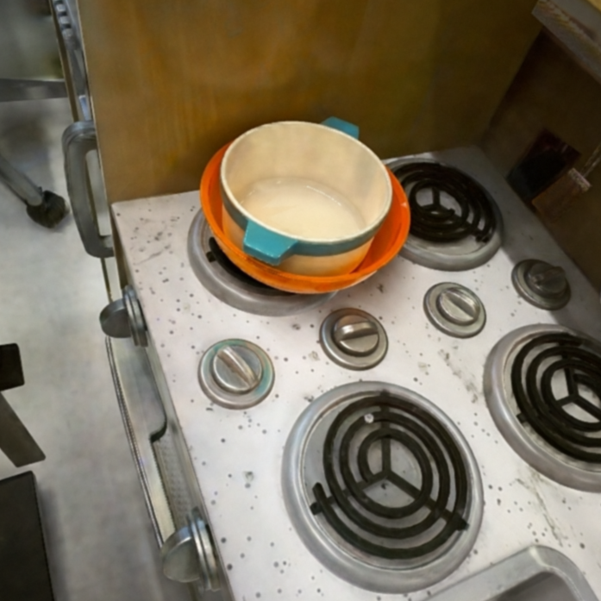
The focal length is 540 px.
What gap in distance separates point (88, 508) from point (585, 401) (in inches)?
28.82

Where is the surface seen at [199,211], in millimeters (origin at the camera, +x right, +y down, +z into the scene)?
(-83, -73, 448)

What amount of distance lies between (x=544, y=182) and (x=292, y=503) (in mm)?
384

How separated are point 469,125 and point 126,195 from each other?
346 mm

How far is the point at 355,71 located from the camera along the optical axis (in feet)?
1.44

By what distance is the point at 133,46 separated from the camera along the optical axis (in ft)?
1.14

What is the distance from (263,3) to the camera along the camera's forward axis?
360mm

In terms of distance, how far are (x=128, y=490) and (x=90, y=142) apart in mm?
608

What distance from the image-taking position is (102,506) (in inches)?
33.09

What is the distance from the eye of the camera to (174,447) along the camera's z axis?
51.3cm

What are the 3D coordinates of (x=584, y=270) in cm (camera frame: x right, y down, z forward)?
(26.1, -2.8, 50.1)

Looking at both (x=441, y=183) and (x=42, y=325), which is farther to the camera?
(x=42, y=325)

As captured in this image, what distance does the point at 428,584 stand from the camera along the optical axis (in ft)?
1.05

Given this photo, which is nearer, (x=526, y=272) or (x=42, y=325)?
(x=526, y=272)

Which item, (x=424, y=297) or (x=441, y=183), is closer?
(x=424, y=297)

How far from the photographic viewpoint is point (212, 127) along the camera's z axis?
426 mm

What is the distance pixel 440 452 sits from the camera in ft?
1.17
